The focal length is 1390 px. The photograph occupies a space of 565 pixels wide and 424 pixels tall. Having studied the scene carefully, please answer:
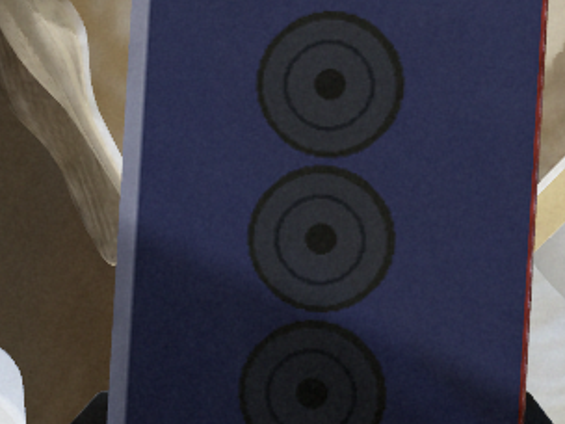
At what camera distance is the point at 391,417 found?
0.13 m

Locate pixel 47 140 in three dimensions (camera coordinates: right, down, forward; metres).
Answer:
(-0.081, -0.025, 0.484)

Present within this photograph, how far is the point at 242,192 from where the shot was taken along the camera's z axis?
136 mm

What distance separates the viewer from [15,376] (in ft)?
1.40

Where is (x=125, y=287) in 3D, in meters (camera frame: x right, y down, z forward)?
(-0.015, 0.007, 0.138)

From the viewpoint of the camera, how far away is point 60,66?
0.34m

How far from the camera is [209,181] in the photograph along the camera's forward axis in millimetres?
137

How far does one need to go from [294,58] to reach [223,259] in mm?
21

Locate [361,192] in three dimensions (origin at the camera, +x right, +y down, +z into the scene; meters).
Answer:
(0.008, -0.002, 0.134)

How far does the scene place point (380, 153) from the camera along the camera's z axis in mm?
134

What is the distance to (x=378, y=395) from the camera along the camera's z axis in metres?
0.13

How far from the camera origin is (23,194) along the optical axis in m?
0.72

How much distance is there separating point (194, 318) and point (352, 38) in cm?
3.1

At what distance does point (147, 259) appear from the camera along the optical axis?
138 millimetres
